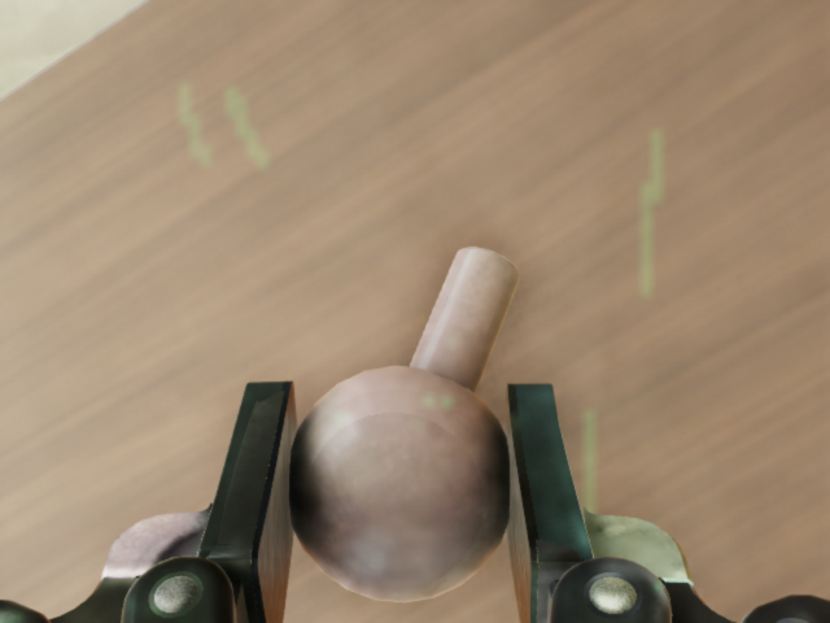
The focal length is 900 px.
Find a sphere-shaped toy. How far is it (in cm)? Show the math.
Position in the image: (406, 535)
Endpoints: (304, 418), (501, 427)
Size in the image = sqrt((501 - 304)^2 + (427 - 418)^2) = 197 px
Physical size: about 2.9 cm
Distance from the camera = focal length * physical size / size in the image = 900 * 2.9 / 197 = 13.2 cm
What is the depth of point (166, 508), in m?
0.18
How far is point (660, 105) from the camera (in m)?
0.17
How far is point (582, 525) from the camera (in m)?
0.11
